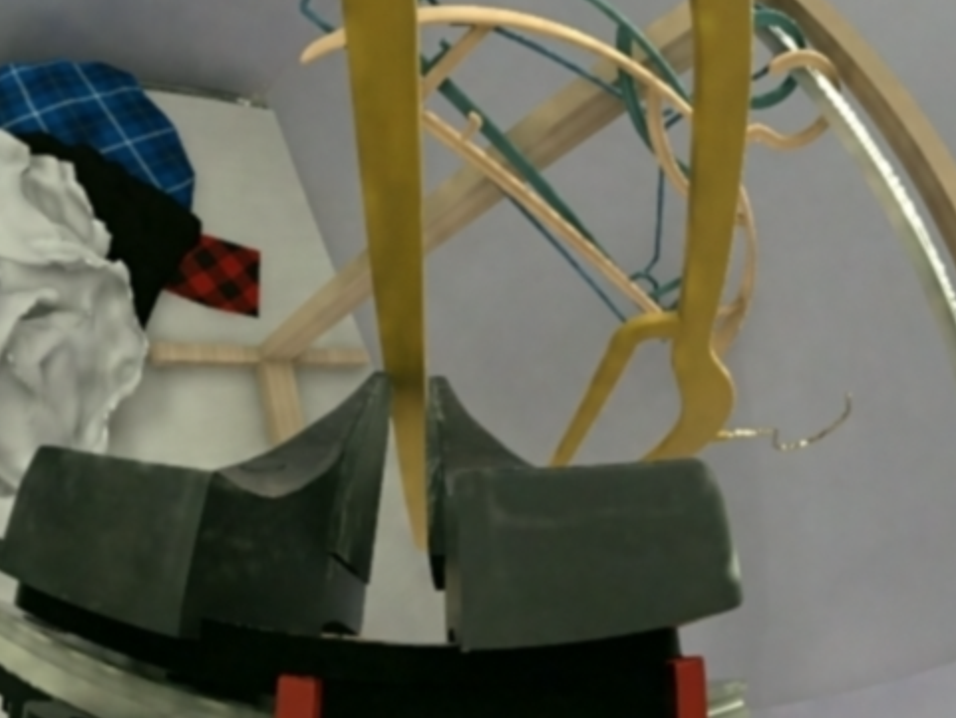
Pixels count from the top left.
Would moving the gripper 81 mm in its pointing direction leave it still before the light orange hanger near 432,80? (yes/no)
Yes.
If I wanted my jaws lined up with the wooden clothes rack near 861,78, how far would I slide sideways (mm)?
right by 230
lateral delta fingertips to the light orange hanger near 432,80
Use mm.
right by 7
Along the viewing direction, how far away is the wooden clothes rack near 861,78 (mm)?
138
